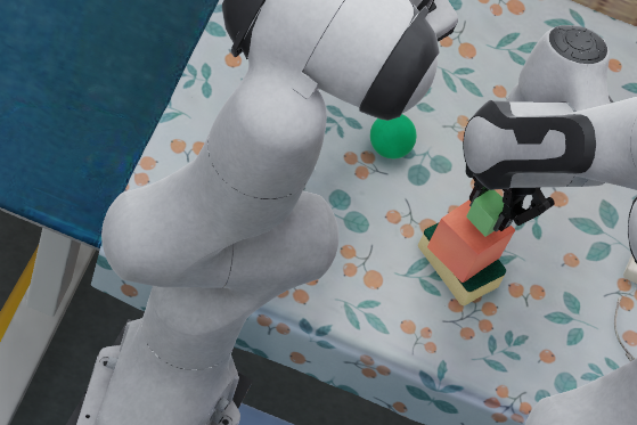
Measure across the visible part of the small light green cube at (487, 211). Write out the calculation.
Real span ~ 3.9 cm
Edge pixels: (475, 198), (496, 220)
Span in the image = sqrt((496 - 475)**2 + (220 - 198)**2) = 30 px
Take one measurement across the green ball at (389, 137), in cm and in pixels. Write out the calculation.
Real span ~ 6.3 cm
Edge pixels: (370, 141), (416, 133)
Span in the image = sqrt((416 - 370)**2 + (141 - 133)**2) = 47 px
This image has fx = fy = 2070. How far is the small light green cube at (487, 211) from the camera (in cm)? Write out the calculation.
Distance from the camera = focal length * real span / span in the image = 2070 * 3.9 / 30 = 269.1 cm
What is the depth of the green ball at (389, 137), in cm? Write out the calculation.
Distance from the camera = focal length * real span / span in the image = 2070 * 6.3 / 47 = 277.5 cm
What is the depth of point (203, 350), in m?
2.33
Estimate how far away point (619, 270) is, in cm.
278.3
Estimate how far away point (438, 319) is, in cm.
266.5
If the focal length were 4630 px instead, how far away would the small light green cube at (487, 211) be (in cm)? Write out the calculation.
Distance from the camera = focal length * real span / span in the image = 4630 * 3.9 / 30 = 601.9 cm
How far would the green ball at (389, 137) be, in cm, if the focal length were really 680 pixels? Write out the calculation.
Distance from the camera = focal length * real span / span in the image = 680 * 6.3 / 47 = 91.1 cm
